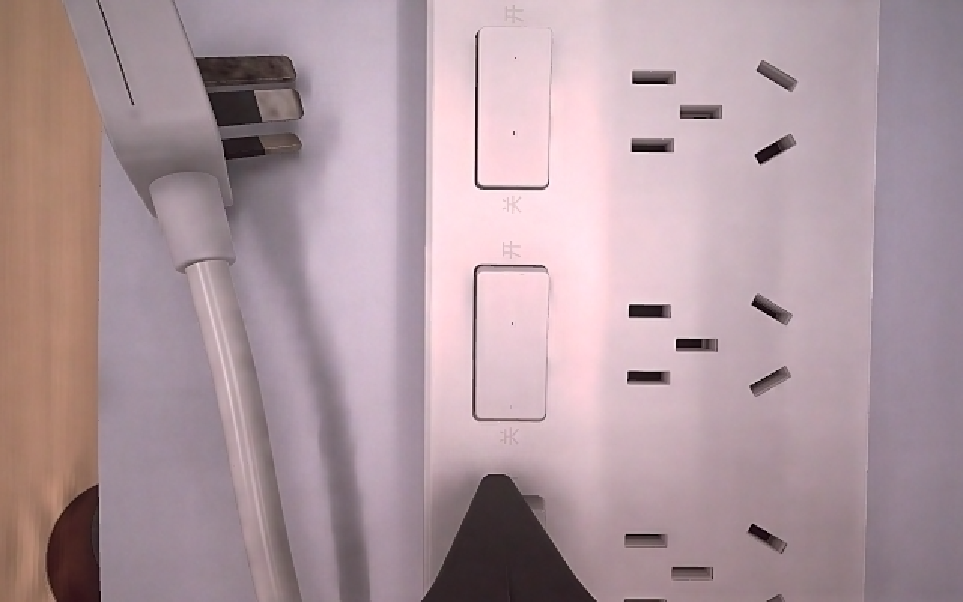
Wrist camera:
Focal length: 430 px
(1) Compute the x-y correction (end-effector frame, no approach) needed to point the gripper at the white power cord at 167,143. Give it in cm. Leave out the unit. Count left and up as positive.
Solution: (+5.7, +6.3)
(2) How far laterally do the gripper fingers have to travel to be aligned with pixel 6,462 in cm? Leave out the unit. Positive means left.
Solution: +14.5
(3) Is pixel 742,364 less than 8 centimetres away from the gripper tips or not? (yes/no)
Solution: Yes.
(4) What's the horizontal offset of pixel 24,104 from the tool tip in this view in cm? Leave out the unit. Use signs: + is left.
Solution: +13.8
